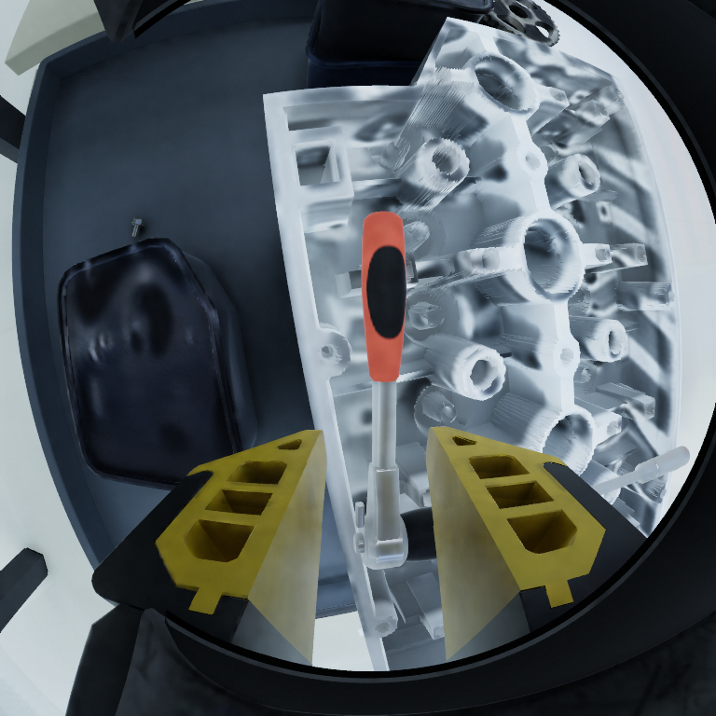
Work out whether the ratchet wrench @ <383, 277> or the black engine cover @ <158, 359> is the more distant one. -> The black engine cover
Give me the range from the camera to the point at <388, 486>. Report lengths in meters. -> 0.114 m
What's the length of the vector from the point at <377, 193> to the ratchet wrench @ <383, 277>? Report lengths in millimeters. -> 71 mm
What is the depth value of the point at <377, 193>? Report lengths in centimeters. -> 15.5 cm
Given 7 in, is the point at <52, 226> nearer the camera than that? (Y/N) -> N
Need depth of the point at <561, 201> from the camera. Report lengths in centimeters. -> 16.2 cm
